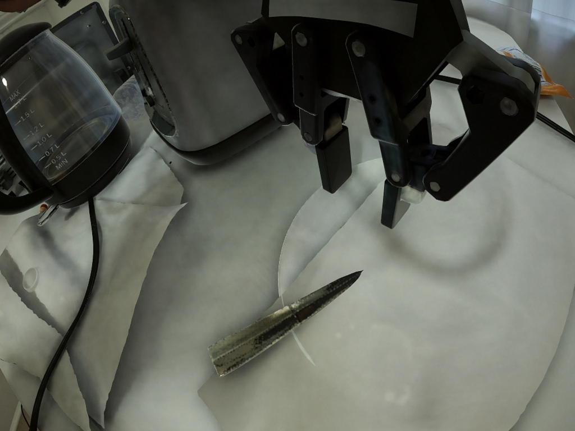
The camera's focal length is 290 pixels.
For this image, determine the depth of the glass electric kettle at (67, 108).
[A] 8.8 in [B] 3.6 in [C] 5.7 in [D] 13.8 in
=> A
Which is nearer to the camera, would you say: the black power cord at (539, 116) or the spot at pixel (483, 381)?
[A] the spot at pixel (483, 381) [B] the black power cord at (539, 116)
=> A
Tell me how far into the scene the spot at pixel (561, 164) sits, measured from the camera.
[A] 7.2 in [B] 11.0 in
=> A
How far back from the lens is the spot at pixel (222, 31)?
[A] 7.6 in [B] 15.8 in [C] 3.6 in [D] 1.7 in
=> A
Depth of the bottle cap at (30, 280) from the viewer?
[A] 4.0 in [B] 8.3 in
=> B
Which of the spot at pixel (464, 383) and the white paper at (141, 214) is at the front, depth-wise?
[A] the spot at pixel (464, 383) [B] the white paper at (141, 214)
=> A
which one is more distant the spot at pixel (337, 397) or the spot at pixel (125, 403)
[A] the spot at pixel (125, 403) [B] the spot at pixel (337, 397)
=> A
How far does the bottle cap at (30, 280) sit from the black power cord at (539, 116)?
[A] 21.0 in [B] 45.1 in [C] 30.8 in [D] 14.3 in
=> A
